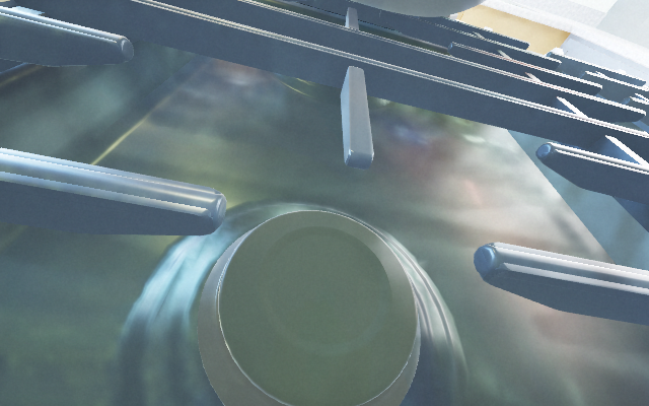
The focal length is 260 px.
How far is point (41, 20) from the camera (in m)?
0.08
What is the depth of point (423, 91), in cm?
12.5
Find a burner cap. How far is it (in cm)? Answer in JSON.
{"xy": [279, 324], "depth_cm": 6.1}
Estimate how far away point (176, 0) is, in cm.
14.3
